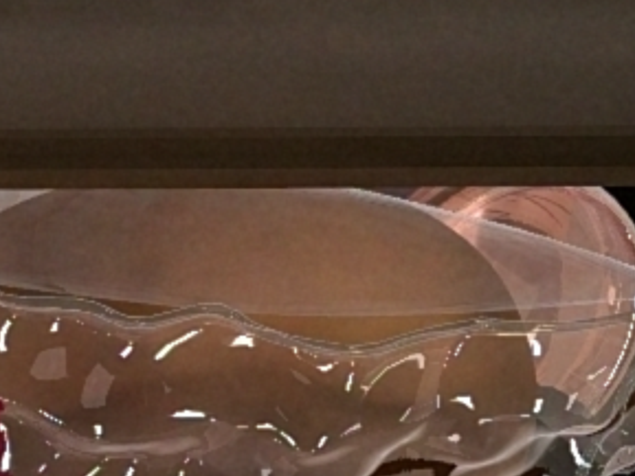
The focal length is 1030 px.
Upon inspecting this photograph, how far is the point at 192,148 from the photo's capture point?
0.063 ft

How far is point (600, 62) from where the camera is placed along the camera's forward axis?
39 millimetres

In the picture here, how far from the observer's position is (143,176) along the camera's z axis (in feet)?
0.063

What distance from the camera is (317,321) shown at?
100 mm

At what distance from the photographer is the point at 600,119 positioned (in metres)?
0.025

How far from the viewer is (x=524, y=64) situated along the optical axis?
38 millimetres

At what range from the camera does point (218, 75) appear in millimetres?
34
